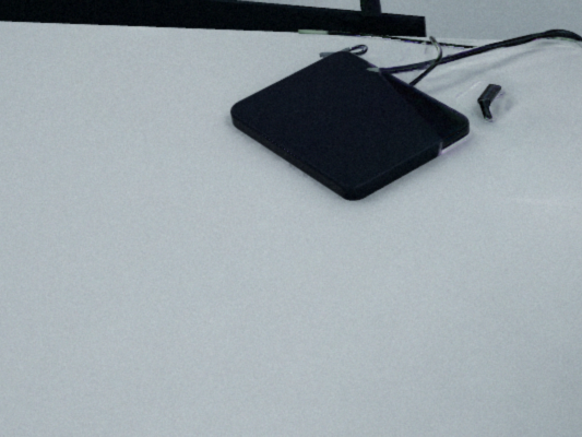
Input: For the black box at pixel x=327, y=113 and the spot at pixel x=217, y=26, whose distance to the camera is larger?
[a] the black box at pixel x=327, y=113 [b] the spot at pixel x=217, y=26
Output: b
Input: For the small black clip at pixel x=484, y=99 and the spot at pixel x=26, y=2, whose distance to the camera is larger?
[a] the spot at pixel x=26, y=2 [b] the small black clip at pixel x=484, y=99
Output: a
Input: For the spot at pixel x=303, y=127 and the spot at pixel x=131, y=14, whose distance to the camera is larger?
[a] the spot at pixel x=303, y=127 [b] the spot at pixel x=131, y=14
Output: b
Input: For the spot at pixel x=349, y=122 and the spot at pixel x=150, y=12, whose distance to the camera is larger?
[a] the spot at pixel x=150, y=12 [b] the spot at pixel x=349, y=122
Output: a
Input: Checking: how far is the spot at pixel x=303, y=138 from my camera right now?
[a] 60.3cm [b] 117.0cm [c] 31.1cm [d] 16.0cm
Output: b
